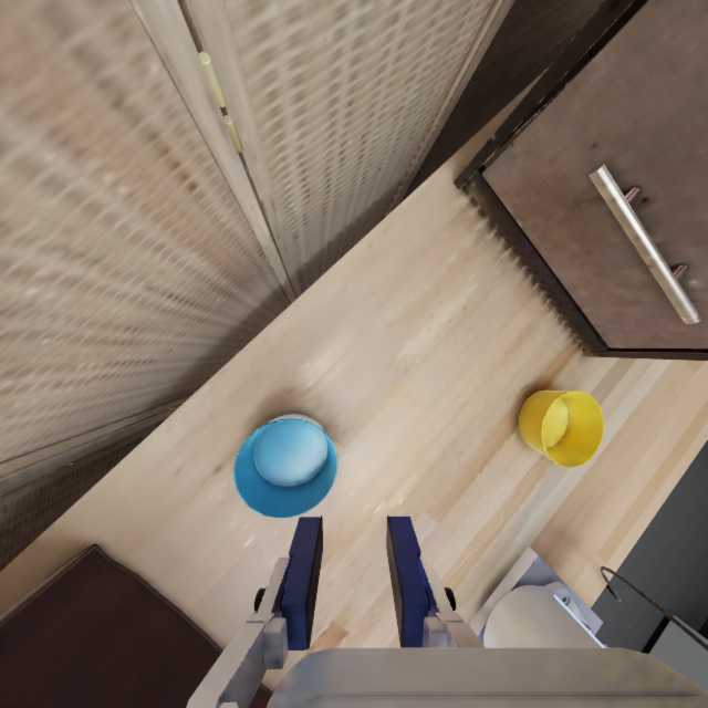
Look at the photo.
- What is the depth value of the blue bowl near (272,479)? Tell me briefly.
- I'd estimate 28.2 centimeters.
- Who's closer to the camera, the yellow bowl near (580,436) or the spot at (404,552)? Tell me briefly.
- It looks like the spot at (404,552) is nearer.
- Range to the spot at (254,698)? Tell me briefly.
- I'd estimate 27.2 centimeters.
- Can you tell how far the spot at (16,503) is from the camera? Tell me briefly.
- Around 50.6 centimeters.
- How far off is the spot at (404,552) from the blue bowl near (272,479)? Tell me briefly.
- About 24.7 centimeters.
